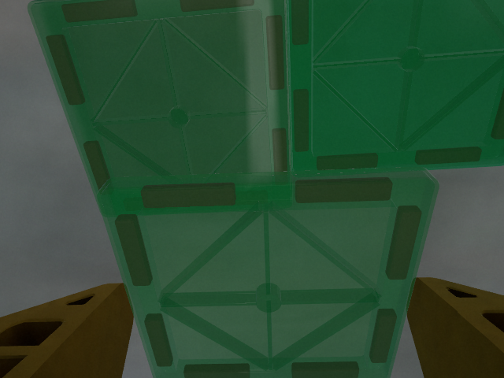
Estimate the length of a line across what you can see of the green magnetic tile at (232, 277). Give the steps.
Real size ≈ 7.4 cm
Endpoints: (122, 281), (418, 271)
Apparent size = √((418 − 122)² + (281 − 271)²) = 296 px
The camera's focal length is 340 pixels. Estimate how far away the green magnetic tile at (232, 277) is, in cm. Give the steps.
Depth = focal length × real size ÷ apparent size = 340 × 7.4 ÷ 296 = 8.5 cm
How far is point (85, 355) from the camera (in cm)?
7.1
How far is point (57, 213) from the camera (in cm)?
14.1
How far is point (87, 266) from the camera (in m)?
0.155
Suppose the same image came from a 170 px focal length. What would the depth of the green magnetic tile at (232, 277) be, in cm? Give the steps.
Depth = focal length × real size ÷ apparent size = 170 × 7.4 ÷ 296 = 4.2 cm
